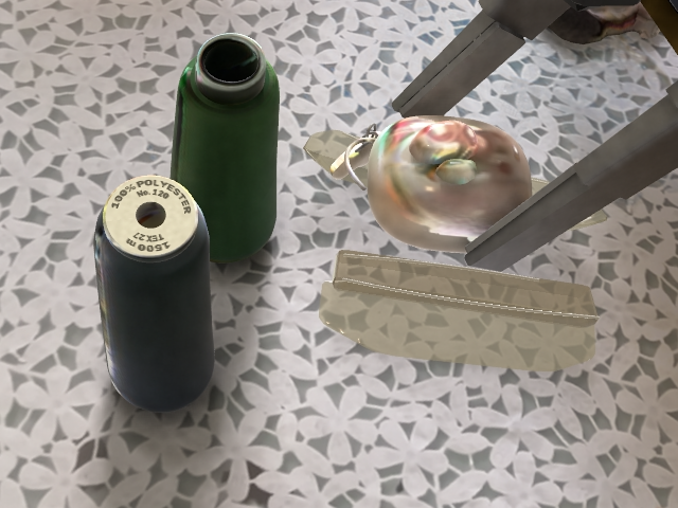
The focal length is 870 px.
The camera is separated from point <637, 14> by 19.8 inches.
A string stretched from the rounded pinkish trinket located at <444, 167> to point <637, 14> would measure 10.8 inches.
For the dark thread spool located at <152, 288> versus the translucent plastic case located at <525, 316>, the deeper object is the translucent plastic case.
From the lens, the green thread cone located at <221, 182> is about 13.5 inches away.
